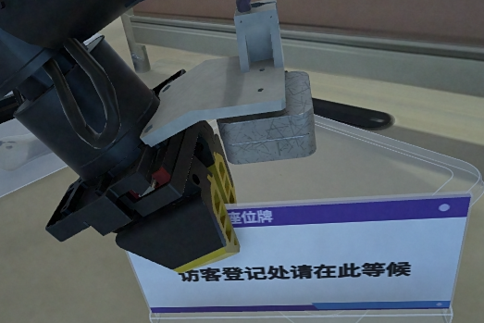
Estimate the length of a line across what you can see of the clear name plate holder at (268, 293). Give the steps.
Real size ≈ 20.3 cm
Opposite edges: (133, 271), (458, 272)
Apparent size = √((458 - 133)² + (272 - 271)²) = 325 px
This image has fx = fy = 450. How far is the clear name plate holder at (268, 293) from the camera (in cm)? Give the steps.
Distance = focal length × real size / apparent size = 450 × 20.3 / 325 = 28.1 cm
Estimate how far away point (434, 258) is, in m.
0.264
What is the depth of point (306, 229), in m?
0.260
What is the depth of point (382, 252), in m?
0.265
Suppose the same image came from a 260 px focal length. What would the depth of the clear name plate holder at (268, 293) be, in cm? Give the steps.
Distance = focal length × real size / apparent size = 260 × 20.3 / 325 = 16.2 cm
